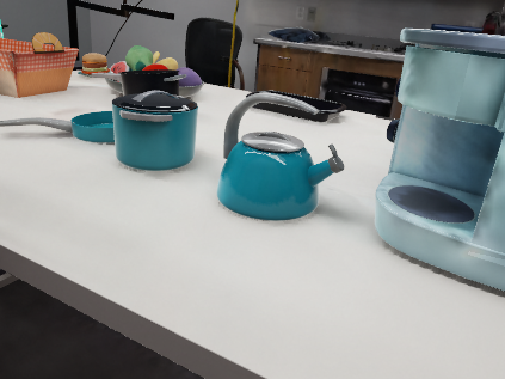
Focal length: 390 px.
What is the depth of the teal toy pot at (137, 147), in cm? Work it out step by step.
Real span ≈ 10.4 cm
Opposite edges: (114, 137), (195, 139)
Span in the image = √((195 − 114)² + (139 − 137)²) = 81 px
Depth = focal length × real span ÷ span in the image = 390 × 10.4 ÷ 81 = 50.1 cm
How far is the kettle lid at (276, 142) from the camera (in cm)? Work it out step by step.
Real span ≈ 7.2 cm
Opposite edges: (242, 142), (303, 142)
Span in the image = 303 − 242 = 61 px
Depth = focal length × real span ÷ span in the image = 390 × 7.2 ÷ 61 = 46.0 cm
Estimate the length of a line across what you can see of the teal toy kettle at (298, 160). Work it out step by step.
Real span ≈ 14.7 cm
Opposite edges: (223, 150), (344, 167)
Span in the image = √((344 − 223)² + (167 − 150)²) = 122 px
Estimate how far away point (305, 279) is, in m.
0.33
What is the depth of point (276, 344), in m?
0.26
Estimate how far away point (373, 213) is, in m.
0.47
